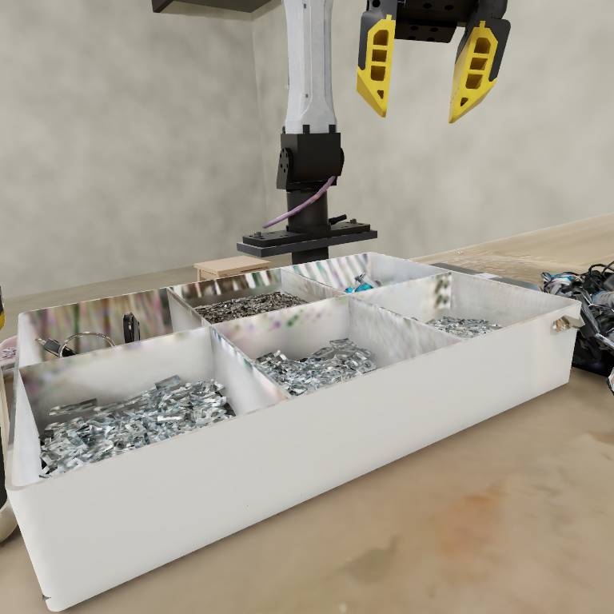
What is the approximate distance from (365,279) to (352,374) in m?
0.124

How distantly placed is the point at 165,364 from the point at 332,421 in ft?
0.313

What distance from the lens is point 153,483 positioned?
134 mm

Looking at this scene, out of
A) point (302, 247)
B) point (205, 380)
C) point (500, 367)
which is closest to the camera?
point (500, 367)

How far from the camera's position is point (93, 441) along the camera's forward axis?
18.9cm

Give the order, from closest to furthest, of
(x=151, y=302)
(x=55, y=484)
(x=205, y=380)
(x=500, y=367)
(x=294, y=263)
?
1. (x=55, y=484)
2. (x=500, y=367)
3. (x=205, y=380)
4. (x=151, y=302)
5. (x=294, y=263)

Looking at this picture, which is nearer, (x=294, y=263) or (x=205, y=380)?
(x=205, y=380)

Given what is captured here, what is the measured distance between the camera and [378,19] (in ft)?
1.086

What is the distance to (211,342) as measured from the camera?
0.226 meters

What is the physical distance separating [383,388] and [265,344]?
0.088m

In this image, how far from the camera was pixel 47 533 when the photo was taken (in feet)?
0.402

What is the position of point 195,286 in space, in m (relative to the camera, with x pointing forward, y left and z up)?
(0.307, 0.075, 0.014)

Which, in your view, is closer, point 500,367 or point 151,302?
point 500,367

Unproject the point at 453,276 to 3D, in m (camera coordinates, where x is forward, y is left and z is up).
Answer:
(0.299, -0.096, 0.020)

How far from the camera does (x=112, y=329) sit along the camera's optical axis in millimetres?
287

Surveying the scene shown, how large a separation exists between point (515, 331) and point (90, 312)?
237 mm

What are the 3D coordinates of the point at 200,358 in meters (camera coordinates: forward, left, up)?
(0.226, 0.053, -0.026)

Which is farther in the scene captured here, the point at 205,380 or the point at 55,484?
the point at 205,380

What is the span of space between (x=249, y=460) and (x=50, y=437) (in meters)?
0.097

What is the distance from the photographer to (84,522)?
5.00 inches

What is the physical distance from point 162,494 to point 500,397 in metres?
0.153

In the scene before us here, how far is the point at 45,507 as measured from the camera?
0.121m

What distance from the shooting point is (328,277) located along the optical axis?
359mm
